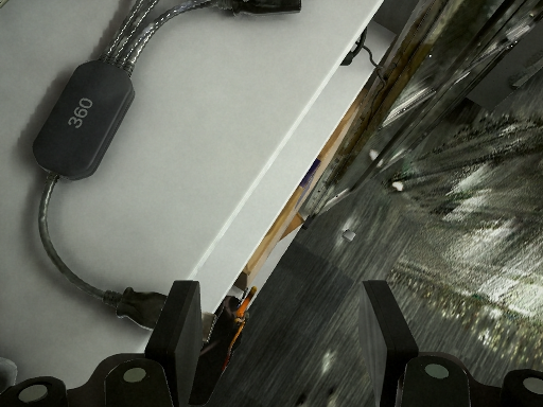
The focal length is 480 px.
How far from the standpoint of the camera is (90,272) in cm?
20.8

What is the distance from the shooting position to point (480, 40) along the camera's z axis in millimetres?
710

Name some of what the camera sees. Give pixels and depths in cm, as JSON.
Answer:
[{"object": "cabinet door", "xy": [460, 37], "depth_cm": 66.1}]

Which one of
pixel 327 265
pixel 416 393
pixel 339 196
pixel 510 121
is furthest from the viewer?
pixel 510 121

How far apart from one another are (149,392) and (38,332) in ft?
0.423

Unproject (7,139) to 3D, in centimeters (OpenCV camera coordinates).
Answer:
(-12.2, -3.0, 22.1)

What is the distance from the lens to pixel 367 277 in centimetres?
160.0

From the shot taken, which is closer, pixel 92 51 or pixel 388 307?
pixel 388 307

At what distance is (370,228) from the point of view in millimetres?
1644

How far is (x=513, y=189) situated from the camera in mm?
1715

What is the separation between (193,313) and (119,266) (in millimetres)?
90

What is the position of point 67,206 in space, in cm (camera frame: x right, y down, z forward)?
(-9.2, 0.1, 21.5)

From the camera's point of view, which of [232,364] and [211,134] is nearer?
[211,134]

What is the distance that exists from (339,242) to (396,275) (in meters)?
0.217

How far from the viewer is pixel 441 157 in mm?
1728

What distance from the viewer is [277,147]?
0.229 m

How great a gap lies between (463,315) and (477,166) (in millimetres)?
533

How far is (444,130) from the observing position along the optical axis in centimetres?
175.5
